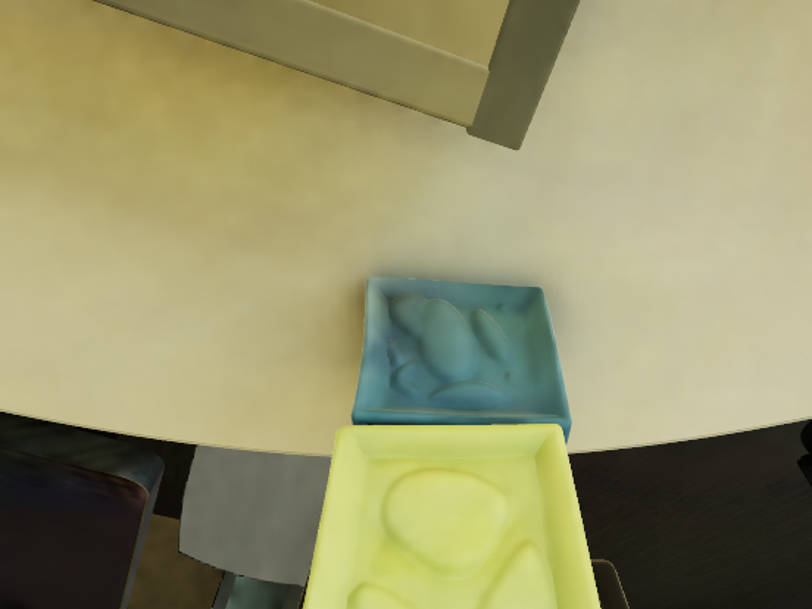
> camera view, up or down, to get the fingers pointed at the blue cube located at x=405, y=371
up
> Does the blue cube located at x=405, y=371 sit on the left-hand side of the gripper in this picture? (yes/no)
Yes
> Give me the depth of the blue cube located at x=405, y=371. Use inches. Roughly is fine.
5
